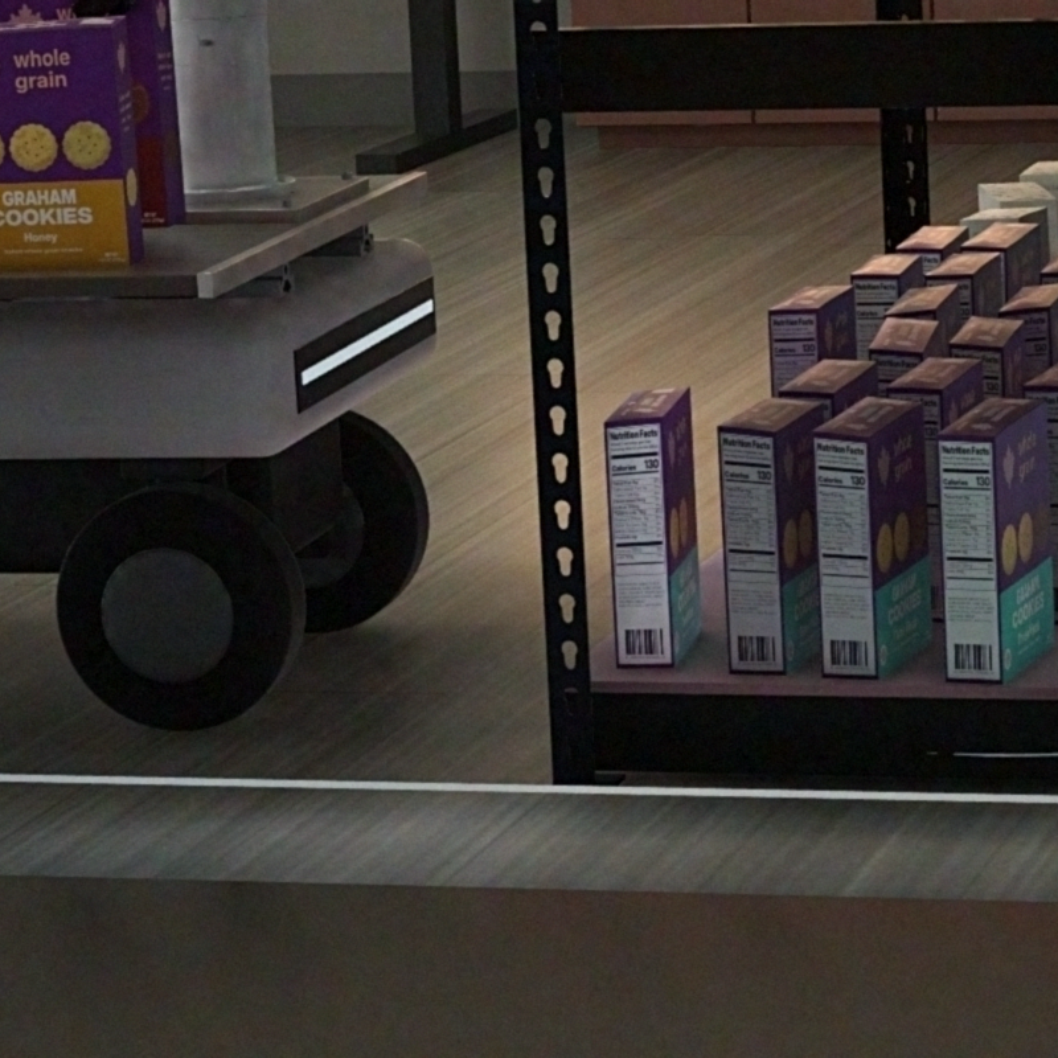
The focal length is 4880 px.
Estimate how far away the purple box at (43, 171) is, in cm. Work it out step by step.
Real span: about 18.9 cm
Edge pixels: (31, 22), (51, 268)
Span in the image = sqrt((51 - 31)^2 + (268 - 22)^2) = 247 px
Distance from the camera = focal length * real span / span in the image = 4880 * 18.9 / 247 = 373.4 cm
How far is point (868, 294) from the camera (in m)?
4.427
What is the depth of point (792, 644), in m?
3.691
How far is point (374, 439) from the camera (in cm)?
426.9
